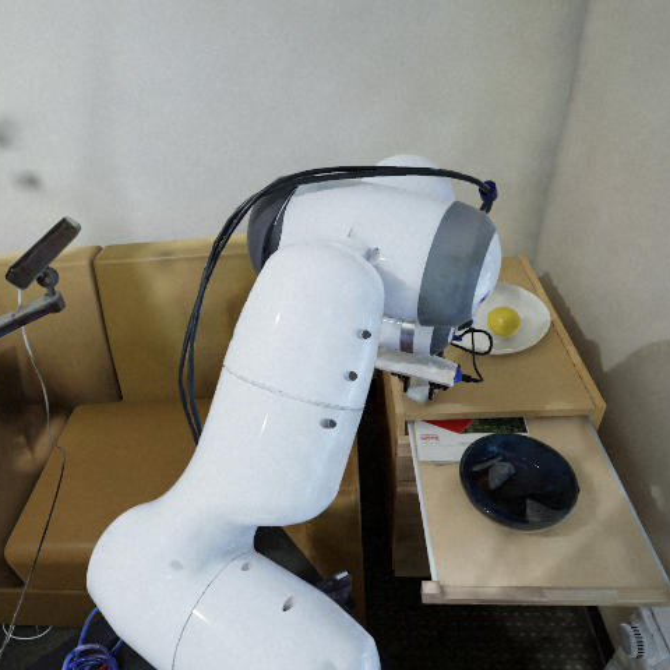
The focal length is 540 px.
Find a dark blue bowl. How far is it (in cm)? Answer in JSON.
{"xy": [497, 443], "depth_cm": 98.8}
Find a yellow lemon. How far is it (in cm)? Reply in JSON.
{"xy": [504, 324], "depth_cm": 116.1}
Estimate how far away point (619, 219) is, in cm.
113.9
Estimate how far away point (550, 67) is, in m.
1.32
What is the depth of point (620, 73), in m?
1.10
